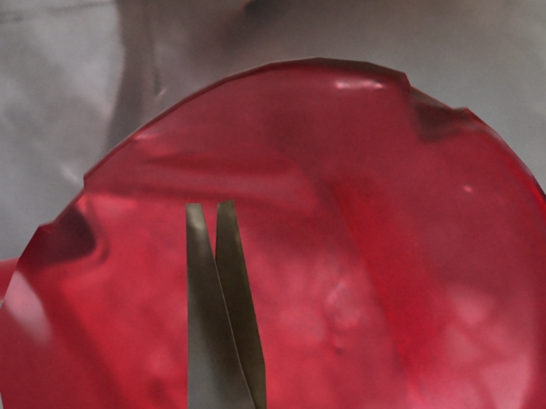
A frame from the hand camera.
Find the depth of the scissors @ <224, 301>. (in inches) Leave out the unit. 5.4
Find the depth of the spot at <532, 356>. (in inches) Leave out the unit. 12.4
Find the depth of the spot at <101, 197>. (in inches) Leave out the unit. 12.6
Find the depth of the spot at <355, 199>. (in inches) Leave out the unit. 12.6
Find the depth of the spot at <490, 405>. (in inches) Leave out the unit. 12.5
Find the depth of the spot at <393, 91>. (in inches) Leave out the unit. 12.4
